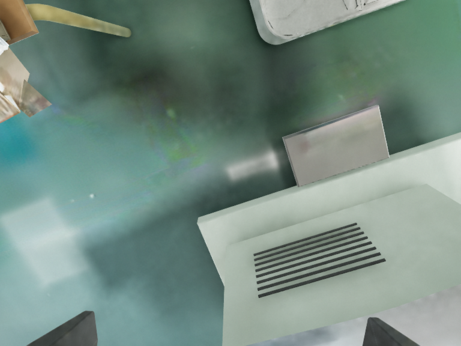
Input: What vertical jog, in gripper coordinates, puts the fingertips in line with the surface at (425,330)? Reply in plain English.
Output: Shift 11 centimeters down.
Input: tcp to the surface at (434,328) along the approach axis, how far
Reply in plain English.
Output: 11 centimeters more.
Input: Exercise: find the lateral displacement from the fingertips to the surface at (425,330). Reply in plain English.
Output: About 15 centimeters right, I think.
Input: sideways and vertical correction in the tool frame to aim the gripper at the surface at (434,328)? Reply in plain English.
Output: It's 15 centimeters right and 10 centimeters down.
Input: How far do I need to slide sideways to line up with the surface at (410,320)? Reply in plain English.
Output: It comes to 14 centimeters right.
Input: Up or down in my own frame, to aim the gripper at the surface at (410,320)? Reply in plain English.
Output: It's down.
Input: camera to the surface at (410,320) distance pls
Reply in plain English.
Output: I'd estimate 26 centimeters.
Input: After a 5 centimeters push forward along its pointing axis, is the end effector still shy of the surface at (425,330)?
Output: yes
